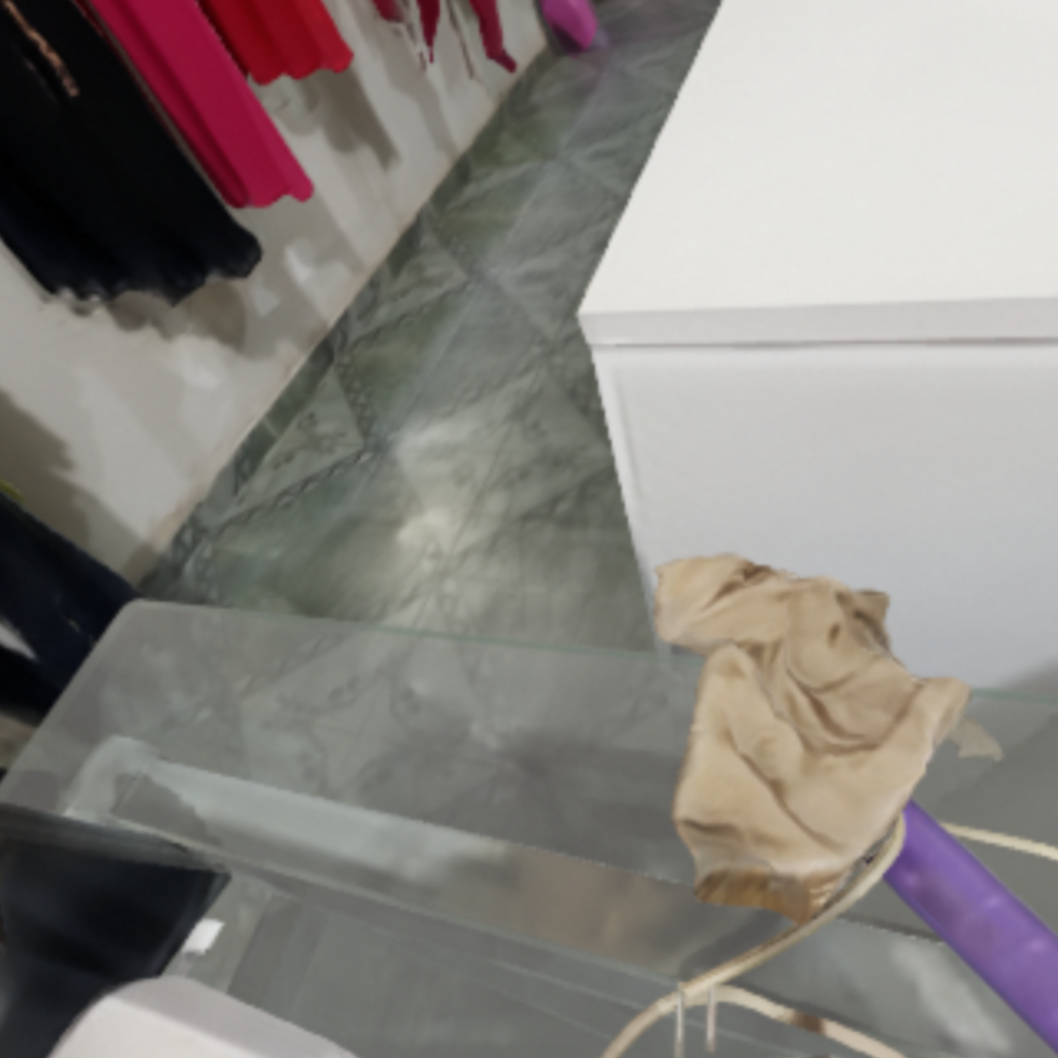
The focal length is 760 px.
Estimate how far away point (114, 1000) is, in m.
0.215
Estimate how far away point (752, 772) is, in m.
0.189
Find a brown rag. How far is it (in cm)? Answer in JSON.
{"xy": [788, 798], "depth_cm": 19.7}
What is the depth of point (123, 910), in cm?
24.3
